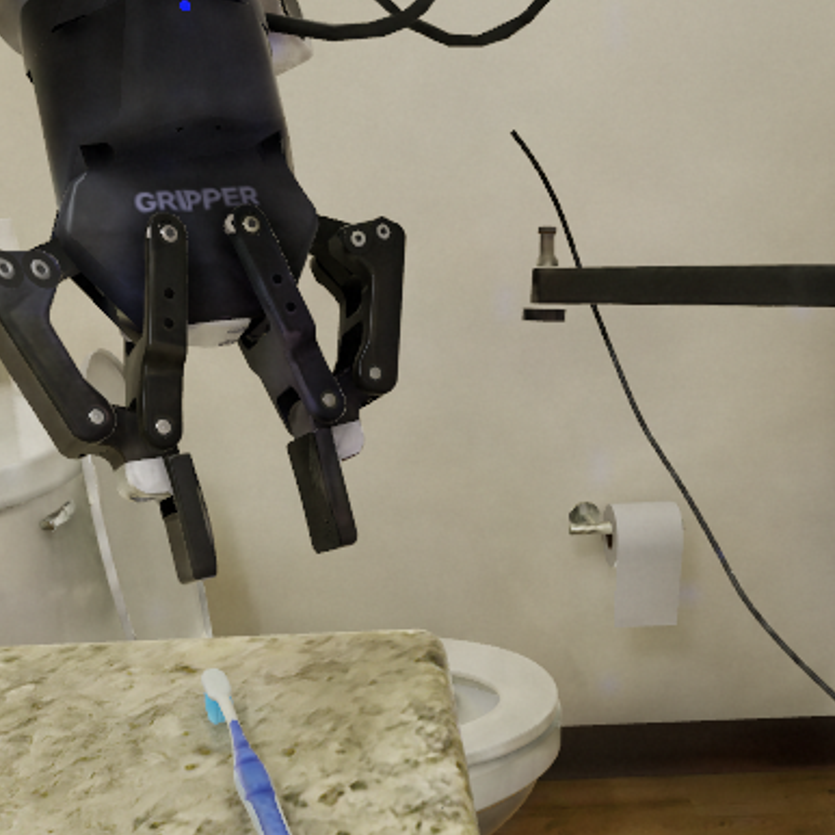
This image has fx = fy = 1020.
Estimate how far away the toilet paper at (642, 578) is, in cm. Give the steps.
True size ≈ 19.6 cm
Endpoints: (642, 501), (642, 626)
Size in the image = 626 - 501 = 125 px
Depth = focal length · true size / size in the image = 1020 · 19.6 / 125 = 159.9 cm
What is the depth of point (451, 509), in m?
1.651
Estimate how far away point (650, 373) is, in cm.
156.6
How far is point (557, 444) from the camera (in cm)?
160.9
